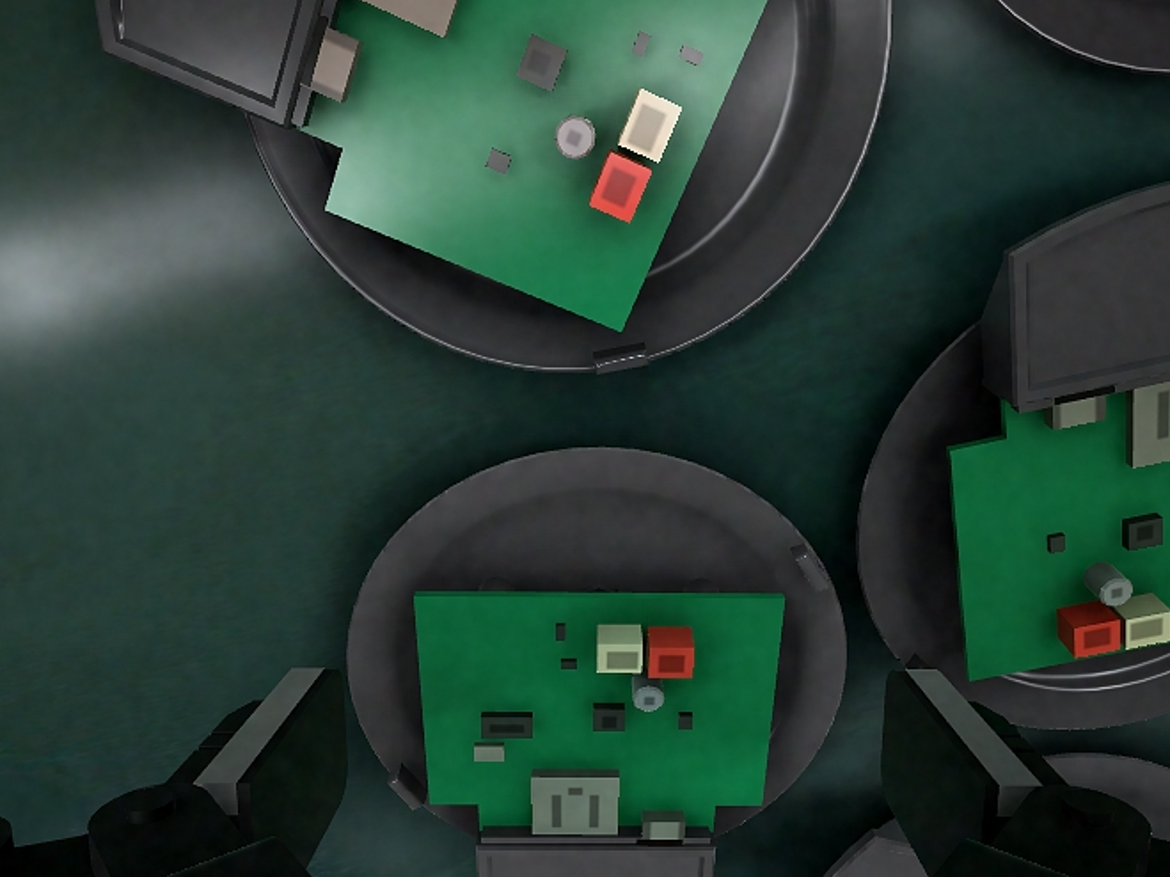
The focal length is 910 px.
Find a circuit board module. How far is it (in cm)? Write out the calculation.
Pixel: (558, 638)
Endpoints: (379, 554), (770, 803)
Span in pixels = √((770 - 379)² + (803 - 554)²) = 464 px
True span ≈ 8.3 cm
Depth = focal length · true span / span in pixels = 910 · 8.3 / 464 = 16.3 cm
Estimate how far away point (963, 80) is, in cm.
13.1
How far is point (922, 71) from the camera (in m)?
0.131
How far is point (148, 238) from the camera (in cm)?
13.8
